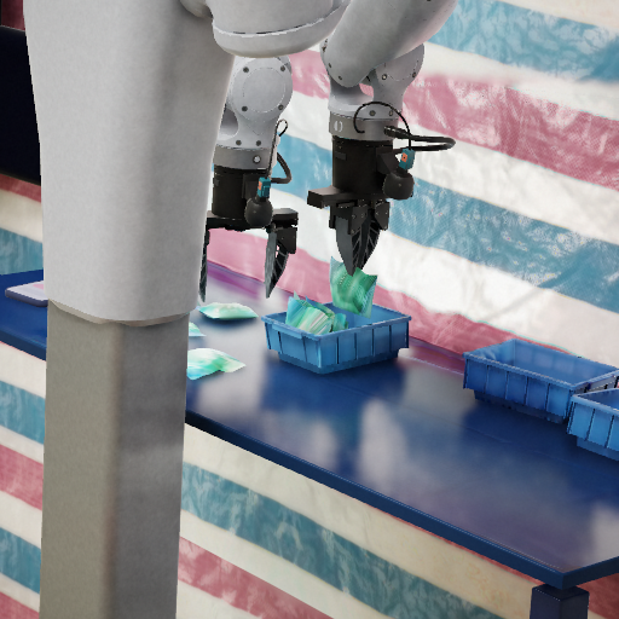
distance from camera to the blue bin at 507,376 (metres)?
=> Around 2.67 meters
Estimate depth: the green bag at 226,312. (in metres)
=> Around 2.95 meters
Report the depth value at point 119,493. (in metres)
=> Around 2.51 meters
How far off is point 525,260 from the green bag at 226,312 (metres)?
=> Around 0.36 meters
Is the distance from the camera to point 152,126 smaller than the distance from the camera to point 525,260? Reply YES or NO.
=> YES
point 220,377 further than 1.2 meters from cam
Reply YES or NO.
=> YES
